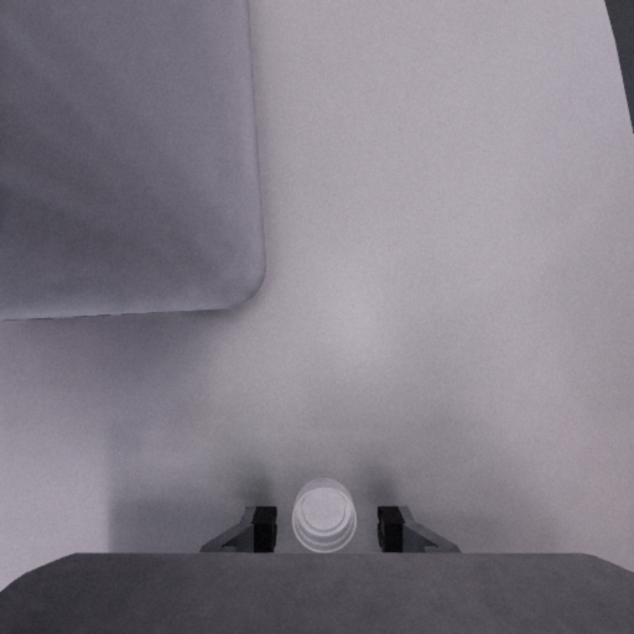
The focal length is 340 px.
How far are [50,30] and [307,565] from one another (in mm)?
136

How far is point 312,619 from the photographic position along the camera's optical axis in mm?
91

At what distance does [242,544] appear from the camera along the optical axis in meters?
0.142

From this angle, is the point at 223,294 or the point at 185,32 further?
the point at 223,294

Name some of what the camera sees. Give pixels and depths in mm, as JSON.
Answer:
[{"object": "clear short cylinder", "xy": [321, 526], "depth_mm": 176}]

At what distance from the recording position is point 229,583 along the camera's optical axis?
0.103 meters

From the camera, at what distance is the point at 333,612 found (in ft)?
0.306

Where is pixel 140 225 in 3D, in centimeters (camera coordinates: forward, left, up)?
(5.3, 2.8, 1.4)

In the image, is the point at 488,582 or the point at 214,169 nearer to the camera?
the point at 214,169

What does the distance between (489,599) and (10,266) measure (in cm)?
13.6

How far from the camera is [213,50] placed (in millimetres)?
90

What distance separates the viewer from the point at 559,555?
116 mm

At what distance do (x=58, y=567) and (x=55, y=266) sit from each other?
12.0cm

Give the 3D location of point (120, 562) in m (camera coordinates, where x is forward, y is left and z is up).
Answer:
(0.111, 0.065, -0.081)

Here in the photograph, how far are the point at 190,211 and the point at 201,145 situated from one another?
17 millimetres

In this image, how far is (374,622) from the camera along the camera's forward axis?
0.090 m

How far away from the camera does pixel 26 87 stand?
29mm

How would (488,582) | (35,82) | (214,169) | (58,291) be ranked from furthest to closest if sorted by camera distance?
(488,582)
(214,169)
(58,291)
(35,82)
